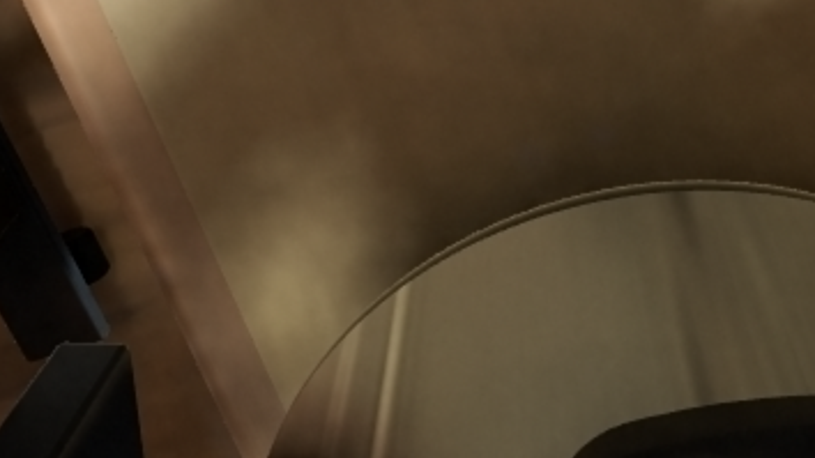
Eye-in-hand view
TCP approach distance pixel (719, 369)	4 inches
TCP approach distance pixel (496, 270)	7 inches
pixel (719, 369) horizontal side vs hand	Right
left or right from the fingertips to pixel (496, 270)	Left
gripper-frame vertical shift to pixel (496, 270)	Down by 3 inches
